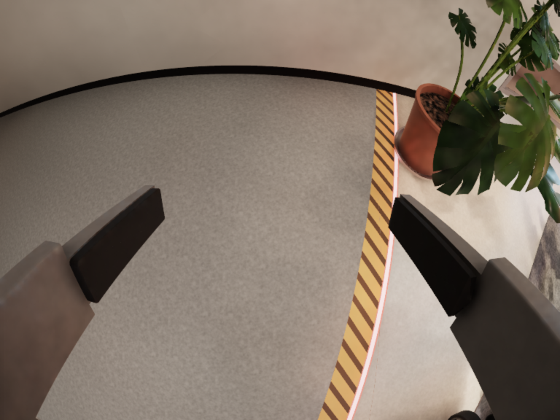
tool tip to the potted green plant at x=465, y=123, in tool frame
right 31.5 centimeters, then up 3.5 centimeters, then forward 27.3 centimeters
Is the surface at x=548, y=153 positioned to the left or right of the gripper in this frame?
right
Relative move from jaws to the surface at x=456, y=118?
right 29.7 centimeters, then up 4.0 centimeters, then forward 27.9 centimeters
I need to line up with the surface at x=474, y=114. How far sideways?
right 33.2 centimeters
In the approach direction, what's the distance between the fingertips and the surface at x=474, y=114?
roughly 27.1 centimeters
